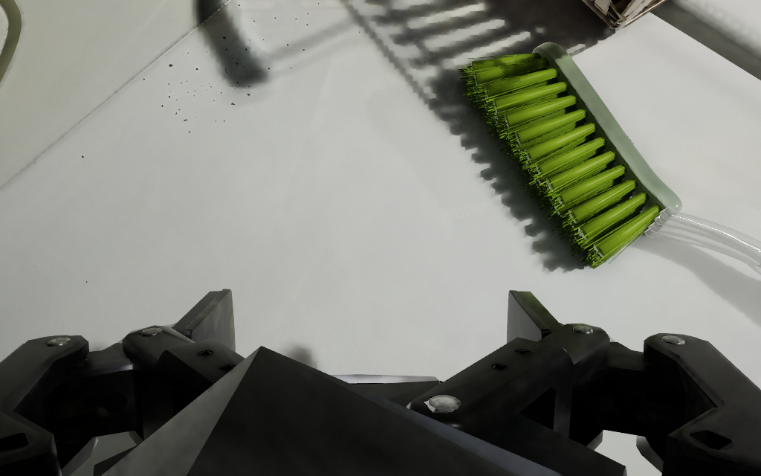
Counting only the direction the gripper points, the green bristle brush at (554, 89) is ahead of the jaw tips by 12.6 cm.
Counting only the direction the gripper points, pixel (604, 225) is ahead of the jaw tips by 9.1 cm.
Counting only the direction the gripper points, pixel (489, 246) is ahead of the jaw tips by 11.9 cm.
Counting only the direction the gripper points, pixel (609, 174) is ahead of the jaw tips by 10.4 cm.
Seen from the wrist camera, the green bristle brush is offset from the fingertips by 9.2 cm right.
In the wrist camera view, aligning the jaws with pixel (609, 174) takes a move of 11.6 cm right and 3.5 cm up.
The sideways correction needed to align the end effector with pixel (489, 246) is 6.1 cm right.
